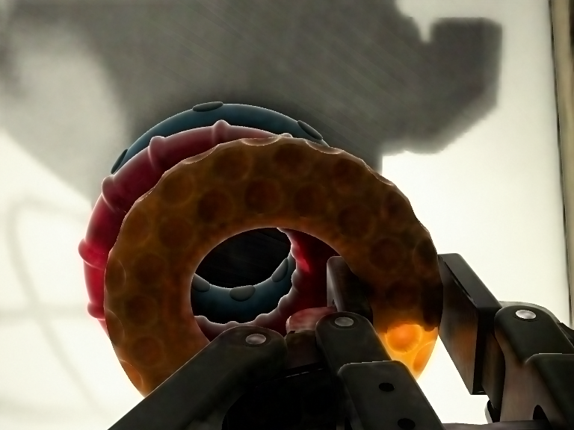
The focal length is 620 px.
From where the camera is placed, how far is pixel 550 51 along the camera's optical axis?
227 millimetres

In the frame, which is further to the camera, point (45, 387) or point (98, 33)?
point (45, 387)

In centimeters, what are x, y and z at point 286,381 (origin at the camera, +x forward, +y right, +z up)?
(11.8, 0.0, -3.2)

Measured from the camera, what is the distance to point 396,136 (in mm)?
234

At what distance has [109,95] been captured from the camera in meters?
0.23

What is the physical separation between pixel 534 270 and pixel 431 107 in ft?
0.27

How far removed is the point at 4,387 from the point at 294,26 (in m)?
0.19

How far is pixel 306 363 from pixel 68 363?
6.71 inches

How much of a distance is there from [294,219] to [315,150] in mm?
17

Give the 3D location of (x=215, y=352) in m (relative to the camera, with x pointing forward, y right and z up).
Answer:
(0.116, -0.013, -0.026)

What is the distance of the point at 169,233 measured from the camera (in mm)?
147

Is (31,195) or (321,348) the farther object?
(31,195)

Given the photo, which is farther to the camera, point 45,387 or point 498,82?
point 45,387

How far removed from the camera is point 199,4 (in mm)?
218

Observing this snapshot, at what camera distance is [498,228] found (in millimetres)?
247

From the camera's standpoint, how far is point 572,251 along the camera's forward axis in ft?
0.80

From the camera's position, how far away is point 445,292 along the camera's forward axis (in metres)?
0.16
